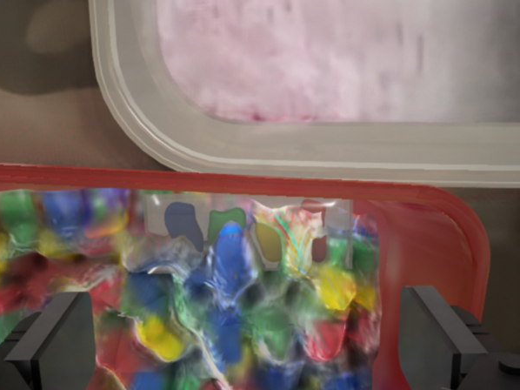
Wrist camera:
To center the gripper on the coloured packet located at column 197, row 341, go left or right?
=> left
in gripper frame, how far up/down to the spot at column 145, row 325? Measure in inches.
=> down: 1.1 in
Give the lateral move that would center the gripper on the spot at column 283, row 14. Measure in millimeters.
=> right: 13 mm
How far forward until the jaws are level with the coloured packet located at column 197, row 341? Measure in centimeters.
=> approximately 6.9 cm
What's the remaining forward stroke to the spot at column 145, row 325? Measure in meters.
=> approximately 0.057 m
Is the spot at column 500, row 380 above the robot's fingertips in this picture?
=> no
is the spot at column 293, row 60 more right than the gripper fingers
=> yes
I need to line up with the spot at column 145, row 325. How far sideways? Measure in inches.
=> left: 1.4 in
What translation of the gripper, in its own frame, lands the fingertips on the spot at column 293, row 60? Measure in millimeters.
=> right: 16 mm, up: 64 mm, forward: 72 mm
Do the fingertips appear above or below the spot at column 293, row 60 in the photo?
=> below
